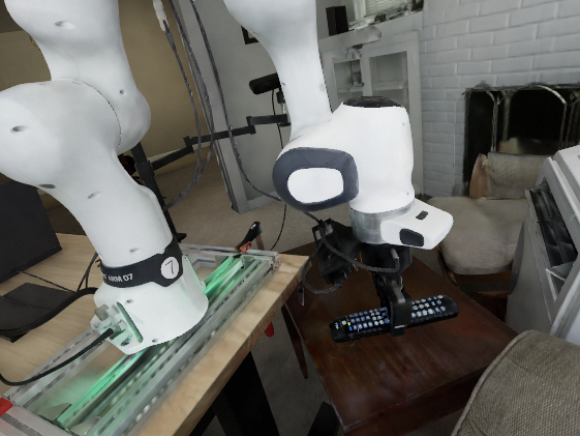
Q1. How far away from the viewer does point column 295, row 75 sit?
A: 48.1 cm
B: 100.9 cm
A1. A

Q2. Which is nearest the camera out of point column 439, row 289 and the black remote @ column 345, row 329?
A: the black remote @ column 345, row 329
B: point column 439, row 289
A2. A

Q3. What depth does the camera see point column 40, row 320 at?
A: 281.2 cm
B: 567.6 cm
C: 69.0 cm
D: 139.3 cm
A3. C

